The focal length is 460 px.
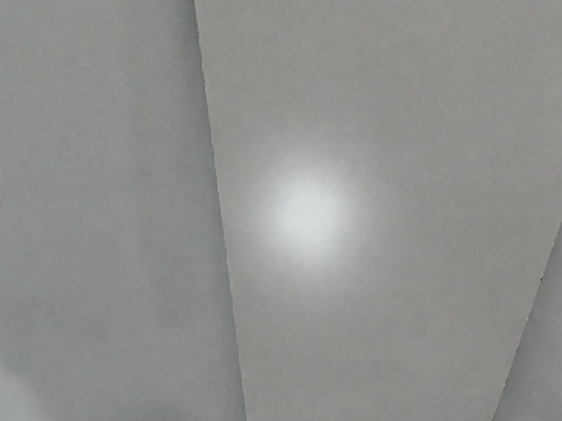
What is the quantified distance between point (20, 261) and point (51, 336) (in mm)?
18

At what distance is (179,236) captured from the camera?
82mm

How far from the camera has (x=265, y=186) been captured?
0.071 metres

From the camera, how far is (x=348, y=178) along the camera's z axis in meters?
0.070

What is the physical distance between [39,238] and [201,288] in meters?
0.029

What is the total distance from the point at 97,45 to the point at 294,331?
0.182 ft

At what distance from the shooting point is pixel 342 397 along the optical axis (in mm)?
93

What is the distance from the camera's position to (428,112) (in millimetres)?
65

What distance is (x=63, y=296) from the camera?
0.090 m

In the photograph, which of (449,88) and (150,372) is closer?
(449,88)

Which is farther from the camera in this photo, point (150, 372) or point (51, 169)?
point (150, 372)

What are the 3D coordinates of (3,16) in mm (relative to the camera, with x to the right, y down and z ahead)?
(-36, -25, 67)

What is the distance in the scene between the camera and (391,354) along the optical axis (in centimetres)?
8.6

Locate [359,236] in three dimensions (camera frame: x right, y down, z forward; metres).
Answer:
(0.013, 0.005, 0.074)

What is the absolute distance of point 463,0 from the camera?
58 millimetres

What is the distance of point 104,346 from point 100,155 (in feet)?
0.140

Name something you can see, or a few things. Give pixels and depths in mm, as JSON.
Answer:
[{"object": "white trim strip", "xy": [434, 48], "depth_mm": 61}]
